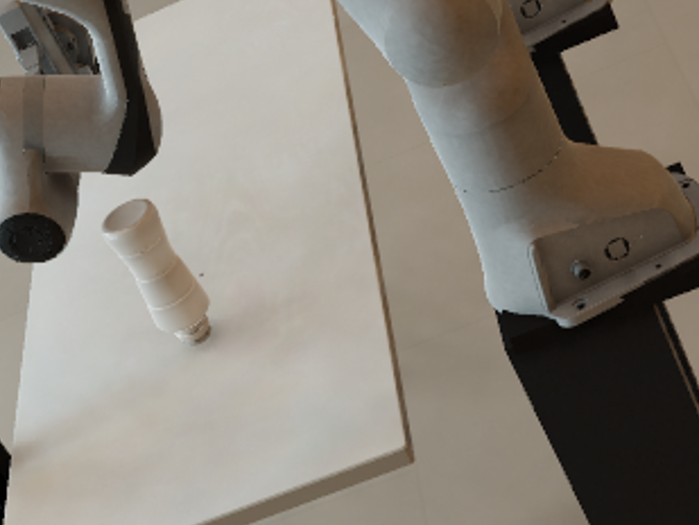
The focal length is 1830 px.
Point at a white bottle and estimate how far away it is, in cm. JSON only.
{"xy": [154, 268], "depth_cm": 197.2}
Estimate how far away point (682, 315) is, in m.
2.79
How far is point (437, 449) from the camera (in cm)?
281.9
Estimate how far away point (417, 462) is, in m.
2.82
